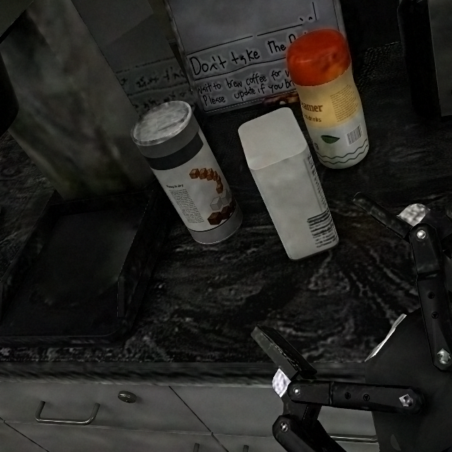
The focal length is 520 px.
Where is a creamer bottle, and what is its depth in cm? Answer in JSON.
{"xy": [323, 121], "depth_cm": 64.4}
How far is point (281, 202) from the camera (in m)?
0.555
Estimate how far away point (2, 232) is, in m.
0.918
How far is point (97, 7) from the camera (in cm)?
64.9
